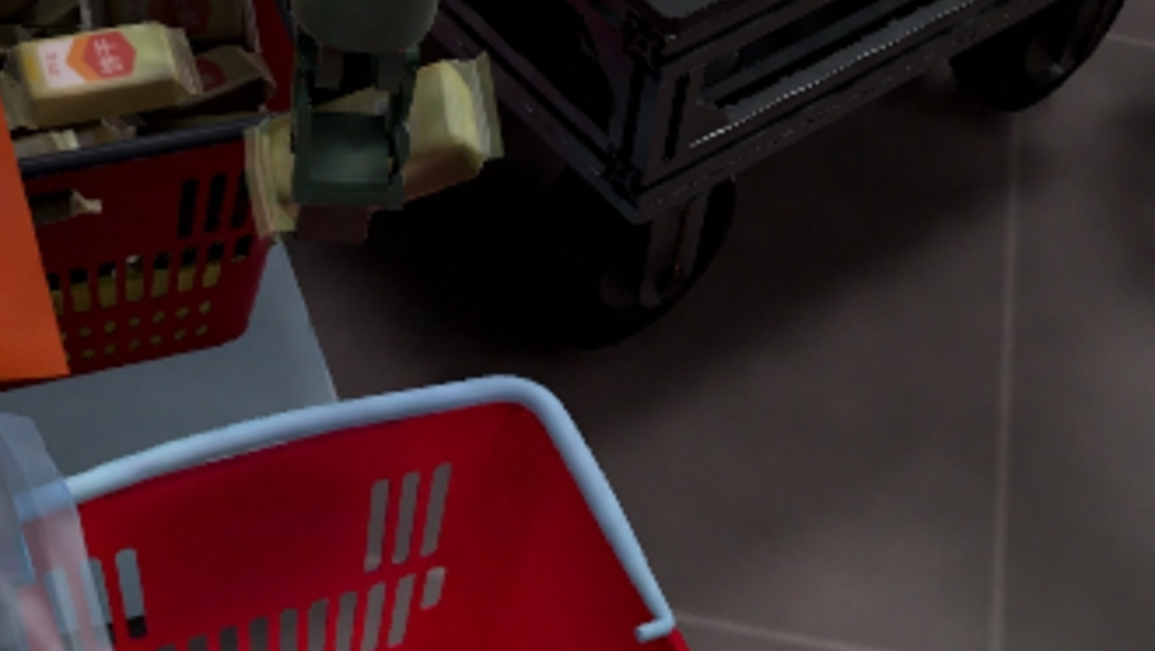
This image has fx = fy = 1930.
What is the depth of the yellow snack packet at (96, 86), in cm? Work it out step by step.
True size ≈ 4.1 cm
Endpoints: (88, 32), (102, 118)
Size in the image = √((102 − 88)² + (118 − 32)²) = 87 px
Distance from the camera = focal length × true size ÷ size in the image = 1930 × 4.1 ÷ 87 = 91.0 cm
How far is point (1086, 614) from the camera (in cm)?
117.1
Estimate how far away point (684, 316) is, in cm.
126.5
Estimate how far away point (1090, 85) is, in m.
1.469
